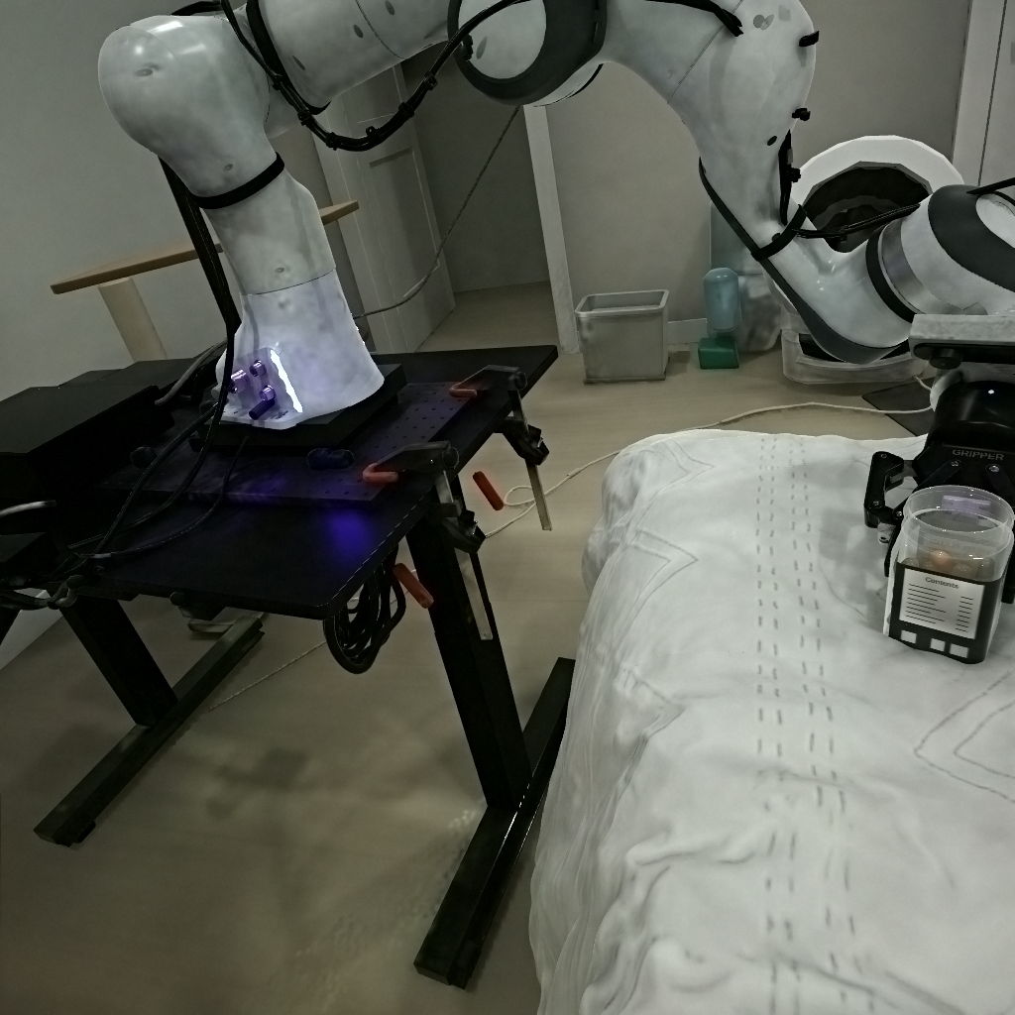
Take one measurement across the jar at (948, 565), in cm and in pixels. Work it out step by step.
True span ≈ 12.0 cm
Edge pixels: (931, 652), (965, 486)
Apparent span = √((965 − 931)² + (652 − 486)²) = 169 px
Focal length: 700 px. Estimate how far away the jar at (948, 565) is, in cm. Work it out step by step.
Depth = focal length × true span / apparent span = 700 × 12.0 / 169 = 49.7 cm
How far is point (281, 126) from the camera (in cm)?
73.3
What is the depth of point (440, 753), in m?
1.387
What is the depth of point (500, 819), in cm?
116.7
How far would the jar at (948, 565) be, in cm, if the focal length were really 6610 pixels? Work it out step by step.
Depth = focal length × true span / apparent span = 6610 × 12.0 / 169 = 469.3 cm
